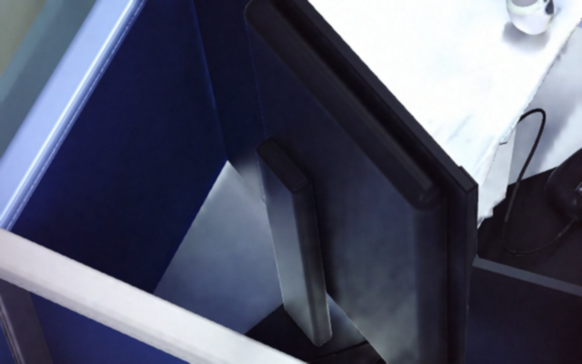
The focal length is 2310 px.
Query: Is the spot at 224,136 set back farther from the camera than the spot at 92,308?
Result: Yep.
Query: How far back from the lens is the spot at 540,257? [meters]
Result: 2.22
Query: what depth is the spot at 498,102 at
[meters]
Result: 2.15
